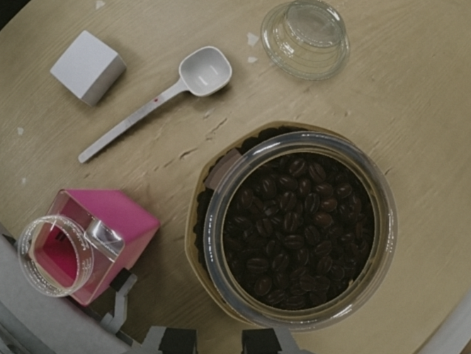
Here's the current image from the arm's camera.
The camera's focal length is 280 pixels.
Lining up with the pink container @ (118, 239) — what's the left/right and up/down move for the gripper?
A) right 6 cm and down 2 cm
B) left 6 cm and down 2 cm
C) left 6 cm and up 2 cm
D) right 6 cm and up 2 cm
C
offset fingertips→the coffee bean @ (268, 192), gripper frame, all three axes
A) right 2 cm, up 5 cm and forward 4 cm
B) left 2 cm, up 5 cm and forward 4 cm
C) left 2 cm, down 5 cm and forward 4 cm
D) right 2 cm, down 5 cm and forward 4 cm
A
Which gripper-frame move puts the fingers right at the glass jar lid @ (307, 40)?
A) right 8 cm, up 18 cm and forward 13 cm
B) left 8 cm, down 18 cm and forward 13 cm
C) right 8 cm, down 18 cm and forward 13 cm
D) left 8 cm, up 18 cm and forward 13 cm
A
